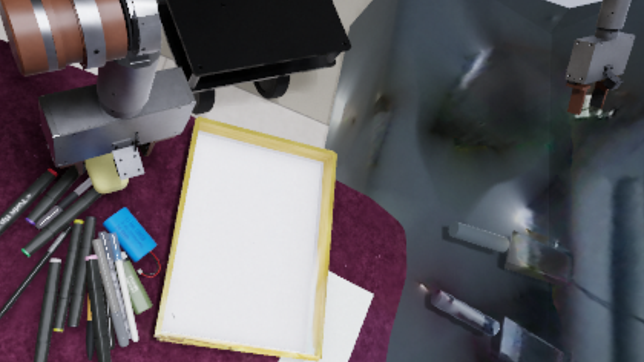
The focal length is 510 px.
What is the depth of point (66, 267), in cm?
63.7
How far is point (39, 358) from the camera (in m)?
0.601
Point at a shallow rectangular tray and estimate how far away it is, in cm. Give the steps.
Position in the image: (278, 301)
Opposite edges: (237, 350), (266, 133)
Size in the image = √((266 - 237)² + (350 - 133)²) = 219 px
Real size ≈ 31.4 cm
Depth = focal length × real size / size in the image = 510 × 31.4 / 219 = 73.1 cm
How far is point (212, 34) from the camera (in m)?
1.254
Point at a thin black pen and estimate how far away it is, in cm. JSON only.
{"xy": [22, 287], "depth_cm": 61.9}
